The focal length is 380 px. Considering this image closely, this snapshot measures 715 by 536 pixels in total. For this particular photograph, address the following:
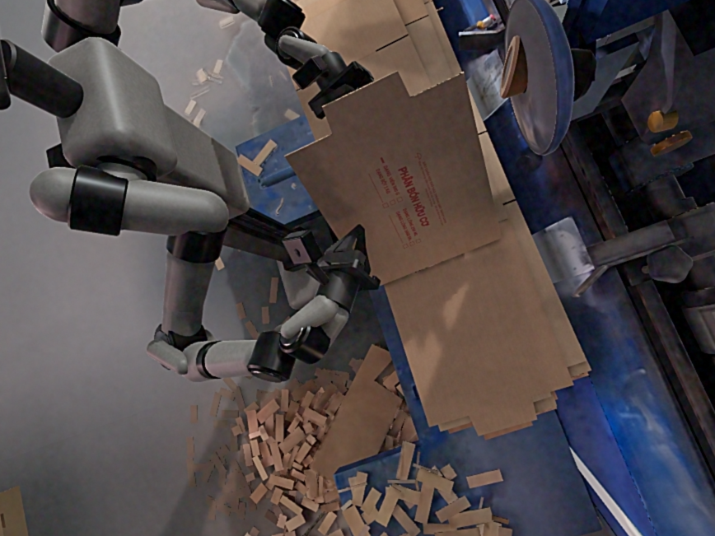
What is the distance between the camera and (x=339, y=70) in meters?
0.605

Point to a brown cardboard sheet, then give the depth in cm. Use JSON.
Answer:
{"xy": [449, 330], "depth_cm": 72.3}

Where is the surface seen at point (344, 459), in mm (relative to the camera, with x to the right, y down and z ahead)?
(-49, 859, 1743)

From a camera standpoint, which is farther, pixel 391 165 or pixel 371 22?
pixel 371 22

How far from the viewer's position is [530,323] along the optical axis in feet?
2.262

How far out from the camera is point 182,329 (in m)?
0.727

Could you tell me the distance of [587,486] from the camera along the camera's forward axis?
1201 mm

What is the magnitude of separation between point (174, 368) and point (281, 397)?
4.177ft

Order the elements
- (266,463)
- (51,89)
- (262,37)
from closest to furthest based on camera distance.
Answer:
(51,89)
(266,463)
(262,37)

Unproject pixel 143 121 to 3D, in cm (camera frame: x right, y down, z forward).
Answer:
(-32.8, -22.8, 61.9)

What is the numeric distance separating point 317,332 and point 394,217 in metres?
0.239

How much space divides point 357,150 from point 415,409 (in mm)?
1070

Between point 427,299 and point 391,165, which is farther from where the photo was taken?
point 427,299

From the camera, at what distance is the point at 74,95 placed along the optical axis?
0.574m

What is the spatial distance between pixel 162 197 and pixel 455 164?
1.496 ft

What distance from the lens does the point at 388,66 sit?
0.813 m

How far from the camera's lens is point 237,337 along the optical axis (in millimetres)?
1975

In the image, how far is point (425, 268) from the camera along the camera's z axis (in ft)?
2.436
